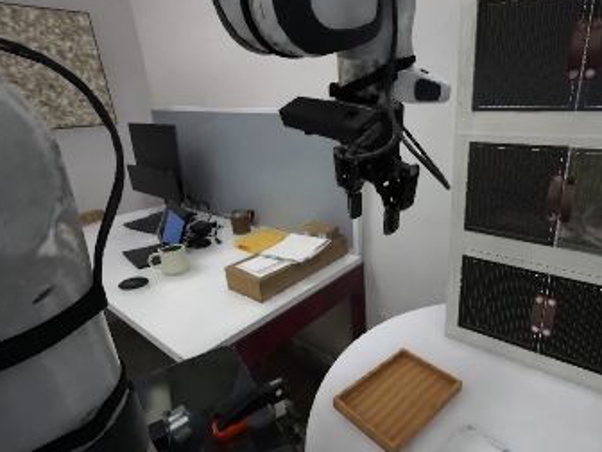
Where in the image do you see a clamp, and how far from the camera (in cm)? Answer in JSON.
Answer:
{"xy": [289, 425], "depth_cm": 52.9}

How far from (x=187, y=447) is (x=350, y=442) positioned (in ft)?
1.166

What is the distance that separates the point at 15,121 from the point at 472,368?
921 millimetres

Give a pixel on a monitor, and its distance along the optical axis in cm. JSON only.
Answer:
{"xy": [146, 142], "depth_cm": 213.8}

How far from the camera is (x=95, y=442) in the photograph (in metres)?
0.279

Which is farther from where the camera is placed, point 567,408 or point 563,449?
point 567,408

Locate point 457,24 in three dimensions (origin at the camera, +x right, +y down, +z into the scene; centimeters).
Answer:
(45.3, -57.5, 101.5)

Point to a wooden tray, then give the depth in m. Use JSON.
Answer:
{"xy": [398, 390], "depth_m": 0.790}

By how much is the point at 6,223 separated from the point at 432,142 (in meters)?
1.176

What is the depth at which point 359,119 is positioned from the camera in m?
0.359

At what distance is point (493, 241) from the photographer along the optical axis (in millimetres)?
780

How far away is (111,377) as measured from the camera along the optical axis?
296mm

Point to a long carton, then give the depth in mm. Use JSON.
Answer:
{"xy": [253, 291], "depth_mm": 1223}

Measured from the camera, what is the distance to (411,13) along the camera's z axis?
38.0 cm

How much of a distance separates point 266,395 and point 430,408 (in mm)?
401

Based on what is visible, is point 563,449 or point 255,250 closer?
point 563,449

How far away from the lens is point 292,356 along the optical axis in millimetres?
2119

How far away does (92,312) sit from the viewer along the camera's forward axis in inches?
10.47

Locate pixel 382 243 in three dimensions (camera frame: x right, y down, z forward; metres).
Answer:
(0.337, 0.067, 1.447)

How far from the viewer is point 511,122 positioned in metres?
0.689

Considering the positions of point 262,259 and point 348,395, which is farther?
point 262,259
